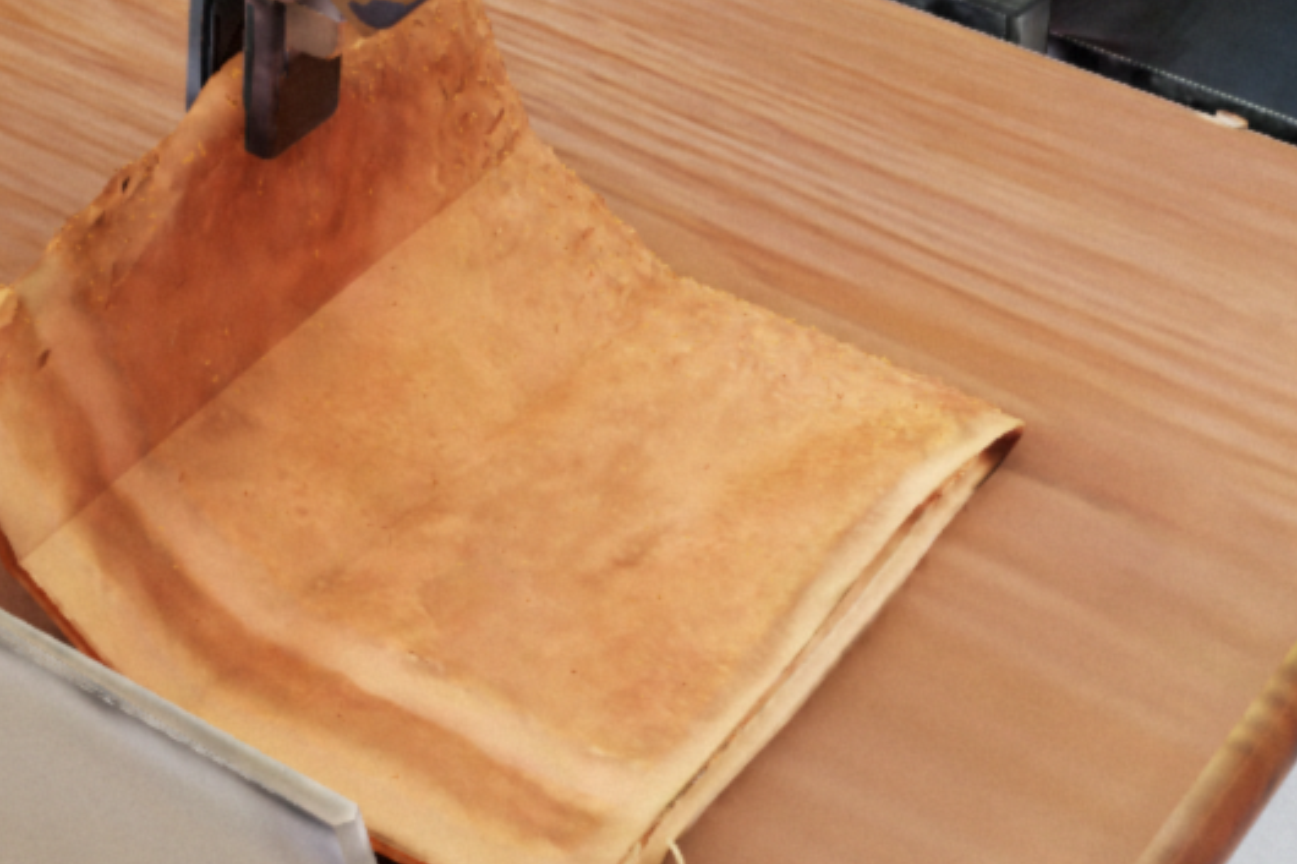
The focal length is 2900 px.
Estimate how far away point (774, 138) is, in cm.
67.3
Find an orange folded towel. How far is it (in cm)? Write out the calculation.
Location: (216, 370)
Opposite edges: (109, 181), (785, 723)
Apparent size = √((785 - 109)² + (723 - 181)²) = 866 px
Actual size ≈ 15.6 cm
Depth = focal length × actual size / apparent size = 2900 × 15.6 / 866 = 52.2 cm
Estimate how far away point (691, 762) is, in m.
0.50
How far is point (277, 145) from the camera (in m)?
0.53
